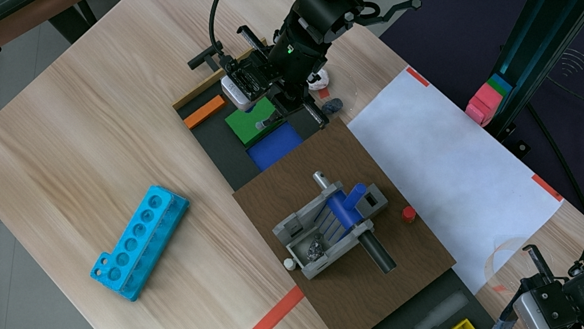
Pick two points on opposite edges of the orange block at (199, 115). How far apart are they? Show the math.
Real size ≈ 6.6 cm
Edges: (186, 125), (222, 99)
Apparent size = sqrt((222 - 186)^2 + (125 - 99)^2) = 44 px
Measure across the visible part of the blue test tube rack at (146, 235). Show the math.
Real size ≈ 15.4 cm
Edges: (111, 290), (167, 189)
Apparent size = sqrt((167 - 111)^2 + (290 - 189)^2) = 115 px
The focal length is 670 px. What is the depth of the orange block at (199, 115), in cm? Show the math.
Distance from the camera = focal length * real size / apparent size = 670 * 6.6 / 44 = 100.5 cm
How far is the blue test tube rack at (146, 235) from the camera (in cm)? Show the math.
Distance from the camera = focal length * real size / apparent size = 670 * 15.4 / 115 = 89.7 cm
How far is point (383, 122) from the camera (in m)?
0.99
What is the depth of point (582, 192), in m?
1.16
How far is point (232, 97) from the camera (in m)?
0.76
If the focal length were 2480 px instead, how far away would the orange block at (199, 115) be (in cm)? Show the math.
Distance from the camera = focal length * real size / apparent size = 2480 * 6.6 / 44 = 372.0 cm
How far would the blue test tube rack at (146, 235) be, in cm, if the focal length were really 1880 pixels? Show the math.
Distance from the camera = focal length * real size / apparent size = 1880 * 15.4 / 115 = 251.8 cm
